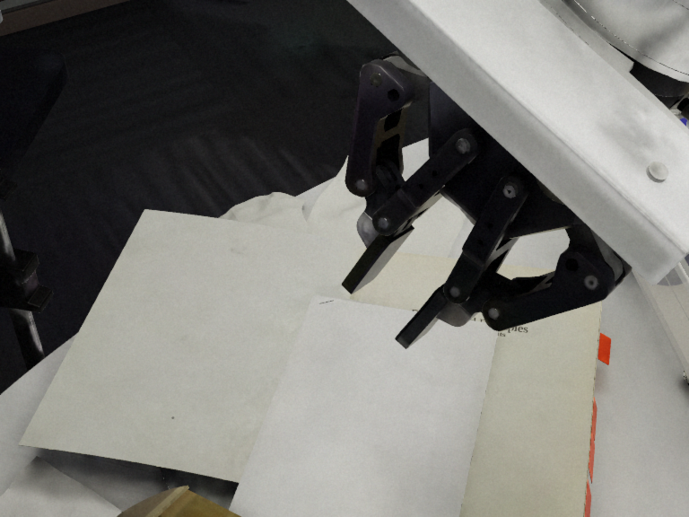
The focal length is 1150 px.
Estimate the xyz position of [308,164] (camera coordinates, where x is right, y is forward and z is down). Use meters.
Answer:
(-0.071, 2.249, -0.184)

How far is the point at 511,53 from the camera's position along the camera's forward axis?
0.34 m

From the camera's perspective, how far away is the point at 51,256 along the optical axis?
2056 millimetres

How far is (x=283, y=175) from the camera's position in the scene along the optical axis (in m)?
2.22

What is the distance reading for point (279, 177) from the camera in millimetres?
2220

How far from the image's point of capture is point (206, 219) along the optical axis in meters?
0.91

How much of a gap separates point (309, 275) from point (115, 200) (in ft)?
4.52

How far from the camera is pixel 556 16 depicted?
36.4cm

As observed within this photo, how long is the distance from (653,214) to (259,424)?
0.47 m

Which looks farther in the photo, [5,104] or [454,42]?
[5,104]

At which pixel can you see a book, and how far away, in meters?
[135,388], 0.779 meters

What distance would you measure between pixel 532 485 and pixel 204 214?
1486mm

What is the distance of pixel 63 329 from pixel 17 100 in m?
1.09

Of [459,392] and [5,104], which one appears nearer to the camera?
[459,392]

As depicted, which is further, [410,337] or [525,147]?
[410,337]

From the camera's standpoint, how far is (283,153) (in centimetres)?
227.7

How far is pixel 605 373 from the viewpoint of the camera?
84.5 cm

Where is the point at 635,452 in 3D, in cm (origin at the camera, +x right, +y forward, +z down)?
(20.1, 79.0, 13.4)
